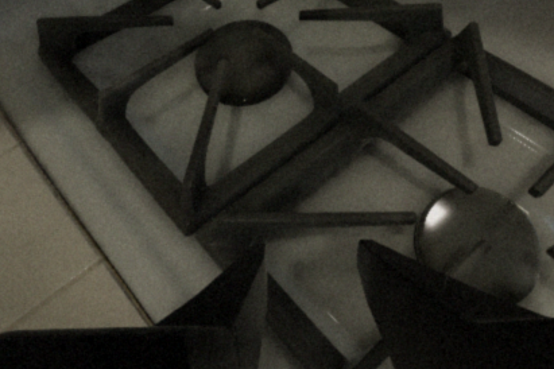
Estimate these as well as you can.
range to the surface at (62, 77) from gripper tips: 0.254 metres
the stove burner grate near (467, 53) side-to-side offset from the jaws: 0.121 metres right
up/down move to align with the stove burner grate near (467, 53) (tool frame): 0.075 metres up
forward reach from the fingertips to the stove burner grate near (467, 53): 0.152 metres
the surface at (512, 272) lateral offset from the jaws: 0.125 metres right
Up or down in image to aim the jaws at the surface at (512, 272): down
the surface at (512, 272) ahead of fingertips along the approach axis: 0.055 metres
